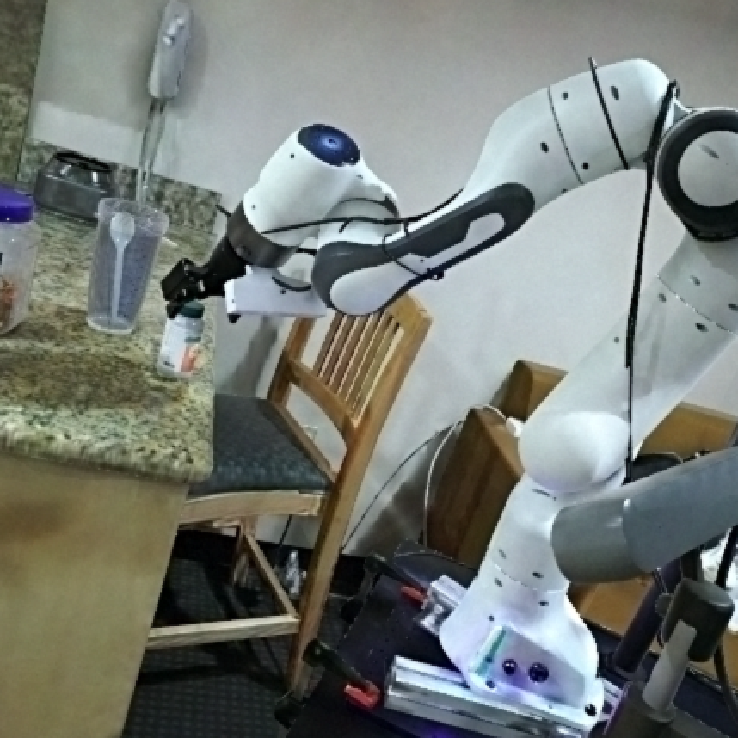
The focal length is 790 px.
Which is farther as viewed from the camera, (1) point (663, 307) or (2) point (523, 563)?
(2) point (523, 563)

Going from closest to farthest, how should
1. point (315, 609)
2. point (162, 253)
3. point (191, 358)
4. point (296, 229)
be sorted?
point (296, 229) < point (191, 358) < point (162, 253) < point (315, 609)

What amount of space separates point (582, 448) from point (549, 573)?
0.665ft

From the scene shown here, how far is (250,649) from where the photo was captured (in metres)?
2.094

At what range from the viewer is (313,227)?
94.6cm

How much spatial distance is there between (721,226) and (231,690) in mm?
1649

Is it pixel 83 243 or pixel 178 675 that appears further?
pixel 178 675

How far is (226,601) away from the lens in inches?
88.39

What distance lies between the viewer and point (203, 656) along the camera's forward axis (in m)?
2.020

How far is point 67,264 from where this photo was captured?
144.1 cm

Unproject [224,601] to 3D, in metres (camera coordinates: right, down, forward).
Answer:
(-0.407, 0.655, 2.243)

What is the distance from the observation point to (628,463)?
85.5 cm

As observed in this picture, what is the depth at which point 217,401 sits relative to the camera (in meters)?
1.892

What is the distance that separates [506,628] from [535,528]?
0.431 feet

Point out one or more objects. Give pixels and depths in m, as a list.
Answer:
- wooden chair (282, 475): 1.710 m
- clear container (116, 312): 1.180 m
- pill bottle (169, 358): 1.115 m

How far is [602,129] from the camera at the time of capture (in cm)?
79.1

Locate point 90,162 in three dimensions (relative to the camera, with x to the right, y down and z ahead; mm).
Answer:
(-624, -463, 1799)

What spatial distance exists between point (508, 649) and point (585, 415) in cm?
32.7
